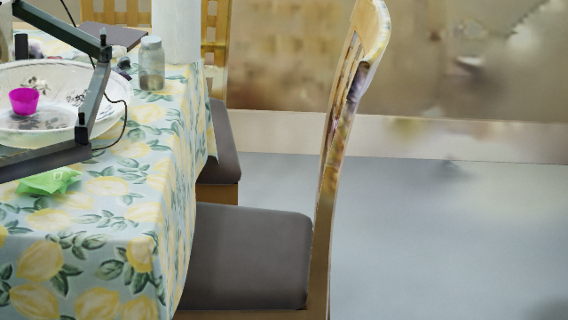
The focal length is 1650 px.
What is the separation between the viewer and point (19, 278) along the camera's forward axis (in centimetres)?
275.4

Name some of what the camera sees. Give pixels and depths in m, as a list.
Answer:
- pink cup (25, 107): 3.106 m
- small glass jar (150, 68): 3.240 m

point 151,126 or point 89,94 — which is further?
point 151,126

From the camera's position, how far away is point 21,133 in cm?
292.5

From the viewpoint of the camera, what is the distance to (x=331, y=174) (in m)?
3.065

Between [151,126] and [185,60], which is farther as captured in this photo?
[185,60]

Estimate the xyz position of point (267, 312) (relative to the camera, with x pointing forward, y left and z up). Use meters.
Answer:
(3.215, 0.032, -0.297)

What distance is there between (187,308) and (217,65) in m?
0.967

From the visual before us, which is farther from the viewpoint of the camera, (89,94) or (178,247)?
(178,247)

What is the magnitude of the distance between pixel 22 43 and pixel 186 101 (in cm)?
35.7

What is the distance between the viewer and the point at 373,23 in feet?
10.472

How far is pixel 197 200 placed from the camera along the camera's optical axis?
12.198 feet

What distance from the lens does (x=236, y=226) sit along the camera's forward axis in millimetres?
3406

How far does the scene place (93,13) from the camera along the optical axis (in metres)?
3.964

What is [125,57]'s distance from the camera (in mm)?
3363

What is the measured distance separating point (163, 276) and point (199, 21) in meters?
0.755

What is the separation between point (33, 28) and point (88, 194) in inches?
31.93

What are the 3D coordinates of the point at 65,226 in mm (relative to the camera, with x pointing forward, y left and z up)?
(2766, 367, -111)
